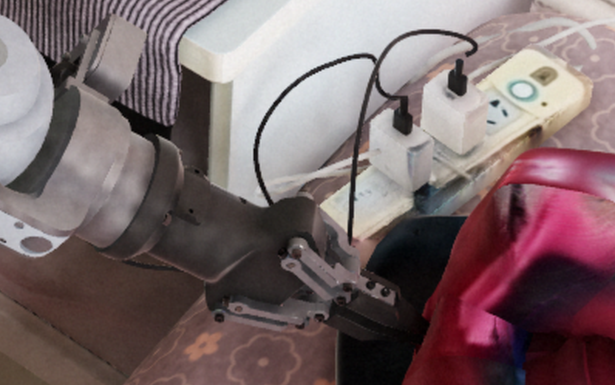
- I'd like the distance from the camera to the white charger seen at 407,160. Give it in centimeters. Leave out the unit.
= 138
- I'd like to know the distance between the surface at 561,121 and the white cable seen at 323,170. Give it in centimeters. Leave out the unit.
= 19
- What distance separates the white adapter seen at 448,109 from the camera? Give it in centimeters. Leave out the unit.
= 140
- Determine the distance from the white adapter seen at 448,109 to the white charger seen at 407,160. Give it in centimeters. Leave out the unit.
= 5
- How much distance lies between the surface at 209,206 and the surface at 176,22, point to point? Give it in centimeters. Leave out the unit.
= 15
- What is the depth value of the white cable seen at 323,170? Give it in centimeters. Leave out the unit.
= 136
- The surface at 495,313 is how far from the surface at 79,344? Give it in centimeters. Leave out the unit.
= 55
